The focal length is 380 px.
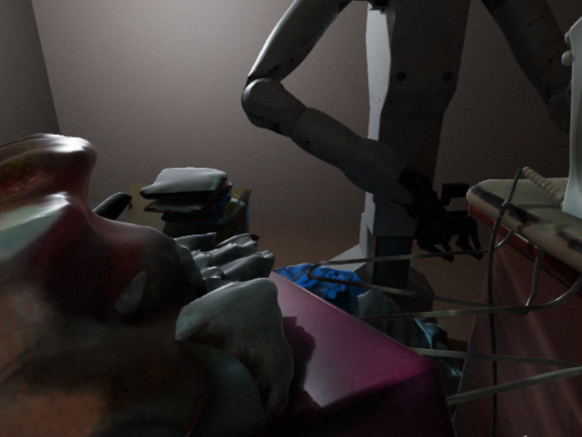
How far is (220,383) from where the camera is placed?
151 millimetres

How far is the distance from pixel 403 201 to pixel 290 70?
473mm

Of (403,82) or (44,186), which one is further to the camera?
(403,82)

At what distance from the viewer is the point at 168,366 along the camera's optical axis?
0.14m

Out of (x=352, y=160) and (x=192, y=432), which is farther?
(x=352, y=160)

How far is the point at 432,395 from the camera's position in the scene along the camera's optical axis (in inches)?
6.75

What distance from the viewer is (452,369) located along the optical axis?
1.09 m

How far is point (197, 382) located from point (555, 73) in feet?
4.00

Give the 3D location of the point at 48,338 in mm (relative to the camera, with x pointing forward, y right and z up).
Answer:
(121, -78, -39)

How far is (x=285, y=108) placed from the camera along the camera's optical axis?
3.037 feet

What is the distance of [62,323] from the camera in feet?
0.42

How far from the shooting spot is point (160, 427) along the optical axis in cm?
12.7

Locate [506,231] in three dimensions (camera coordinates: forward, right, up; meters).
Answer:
(0.459, 0.251, -0.015)

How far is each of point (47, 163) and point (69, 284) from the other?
6.3 cm

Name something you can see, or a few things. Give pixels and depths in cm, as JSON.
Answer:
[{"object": "grey crumpled cloth", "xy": [234, 347], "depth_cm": 15.3}, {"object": "iron cord", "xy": [501, 210], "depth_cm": 36.9}]

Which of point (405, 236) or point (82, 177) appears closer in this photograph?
point (82, 177)

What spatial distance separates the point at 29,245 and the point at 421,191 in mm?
813

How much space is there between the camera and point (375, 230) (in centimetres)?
126.7
